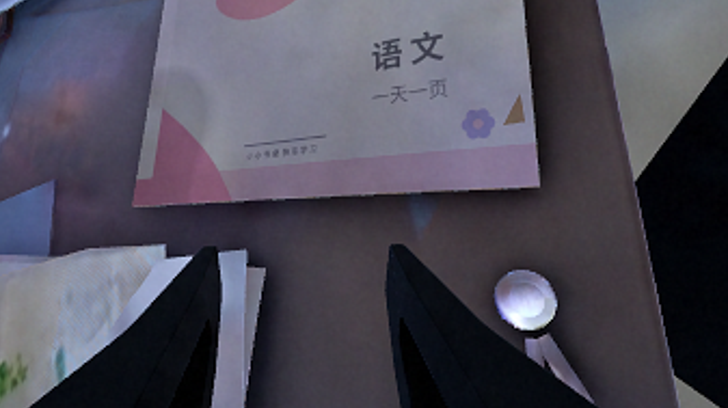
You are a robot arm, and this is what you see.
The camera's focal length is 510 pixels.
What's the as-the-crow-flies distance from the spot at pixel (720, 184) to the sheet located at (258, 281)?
0.578 m

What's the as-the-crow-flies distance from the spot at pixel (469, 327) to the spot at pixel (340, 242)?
0.154 m

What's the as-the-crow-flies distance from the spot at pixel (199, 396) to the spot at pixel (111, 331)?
0.187 m

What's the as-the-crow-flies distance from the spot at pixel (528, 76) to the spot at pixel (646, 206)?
0.518 m

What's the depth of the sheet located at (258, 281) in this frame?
0.233 m

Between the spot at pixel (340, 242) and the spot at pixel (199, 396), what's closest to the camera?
the spot at pixel (199, 396)

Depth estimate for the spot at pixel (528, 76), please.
0.194 m

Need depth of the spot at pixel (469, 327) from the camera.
0.080 m

